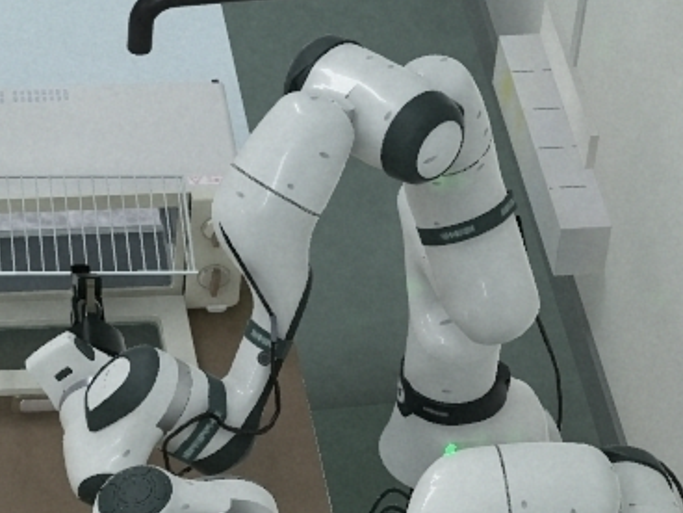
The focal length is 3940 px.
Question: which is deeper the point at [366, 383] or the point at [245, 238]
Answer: the point at [366, 383]

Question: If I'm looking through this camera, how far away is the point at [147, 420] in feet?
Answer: ~13.8 ft

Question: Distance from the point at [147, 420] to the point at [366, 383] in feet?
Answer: ~5.3 ft

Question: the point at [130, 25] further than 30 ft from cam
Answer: no

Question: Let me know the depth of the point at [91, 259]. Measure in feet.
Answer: ~15.7 ft

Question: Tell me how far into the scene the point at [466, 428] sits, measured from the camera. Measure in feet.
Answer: ~15.3 ft

